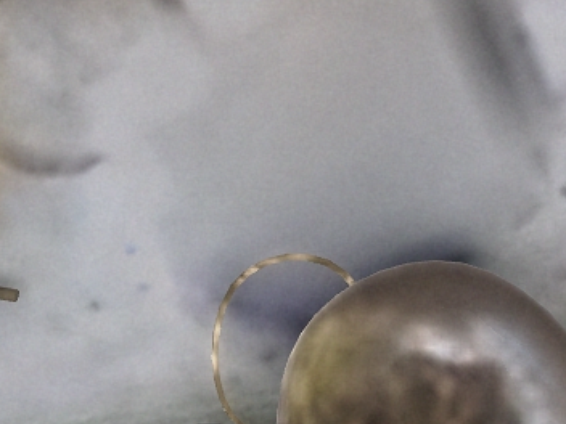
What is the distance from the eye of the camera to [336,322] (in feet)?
0.498

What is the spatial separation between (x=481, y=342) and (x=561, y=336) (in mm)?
21

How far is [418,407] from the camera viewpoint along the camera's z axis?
0.455ft

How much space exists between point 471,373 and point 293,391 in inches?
1.34

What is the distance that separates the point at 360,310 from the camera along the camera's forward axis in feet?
0.492

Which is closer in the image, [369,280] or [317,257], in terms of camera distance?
[369,280]

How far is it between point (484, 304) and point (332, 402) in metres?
0.032

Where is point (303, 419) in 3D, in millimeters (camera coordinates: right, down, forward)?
(4, 37, 147)

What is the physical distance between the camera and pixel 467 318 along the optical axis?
14.0cm

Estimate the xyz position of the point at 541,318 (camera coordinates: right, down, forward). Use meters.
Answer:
(0.048, 0.020, 0.148)

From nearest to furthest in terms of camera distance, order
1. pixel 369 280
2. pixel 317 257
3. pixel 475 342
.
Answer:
pixel 475 342, pixel 369 280, pixel 317 257

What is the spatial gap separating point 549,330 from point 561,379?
0.010m

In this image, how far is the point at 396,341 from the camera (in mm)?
141

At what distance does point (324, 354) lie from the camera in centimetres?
15.0

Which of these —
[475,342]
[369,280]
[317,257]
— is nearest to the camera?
[475,342]

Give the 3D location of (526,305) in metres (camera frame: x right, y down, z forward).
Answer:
(0.045, 0.017, 0.148)

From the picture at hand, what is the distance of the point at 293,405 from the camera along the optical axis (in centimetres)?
15.0

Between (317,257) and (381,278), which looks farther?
(317,257)

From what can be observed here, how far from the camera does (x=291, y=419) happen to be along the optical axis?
0.150m

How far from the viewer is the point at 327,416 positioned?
5.69 inches

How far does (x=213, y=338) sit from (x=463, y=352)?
7.1 cm

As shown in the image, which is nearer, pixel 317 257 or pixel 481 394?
pixel 481 394
